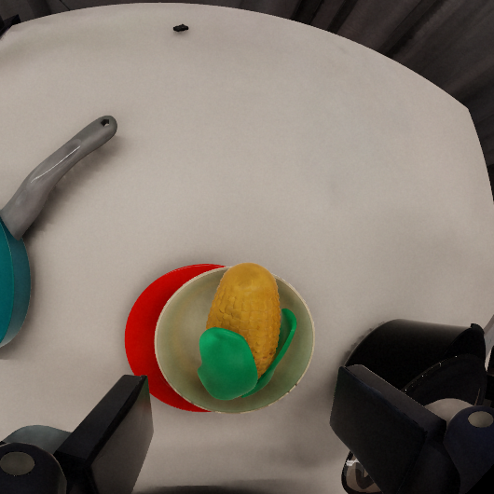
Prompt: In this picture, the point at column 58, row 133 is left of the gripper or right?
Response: From what I can see, left.

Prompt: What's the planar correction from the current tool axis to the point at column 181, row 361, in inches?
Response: The in-plane displacement from the gripper axis to the point at column 181, row 361 amounts to 1.1 inches left and 0.7 inches down.

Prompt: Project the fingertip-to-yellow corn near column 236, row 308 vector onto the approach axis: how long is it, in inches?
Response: Around 1.4 inches forward.

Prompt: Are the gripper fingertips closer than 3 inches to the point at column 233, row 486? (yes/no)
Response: No.

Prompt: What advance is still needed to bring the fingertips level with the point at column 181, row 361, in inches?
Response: Approx. 2.9 inches.

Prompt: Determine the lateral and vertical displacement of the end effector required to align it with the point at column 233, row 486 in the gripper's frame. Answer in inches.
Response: Move the gripper 0.3 inches right and 6.1 inches down.

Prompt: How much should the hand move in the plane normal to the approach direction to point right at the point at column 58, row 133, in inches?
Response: Go 5.0 inches left and 5.2 inches up.

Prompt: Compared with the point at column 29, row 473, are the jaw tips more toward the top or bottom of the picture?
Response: The jaw tips are closer to the top edge than the point at column 29, row 473.

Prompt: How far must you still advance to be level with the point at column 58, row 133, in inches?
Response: That'd be 3.1 inches.

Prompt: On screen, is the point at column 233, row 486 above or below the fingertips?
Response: In the picture, the point at column 233, row 486 is below the fingertips.

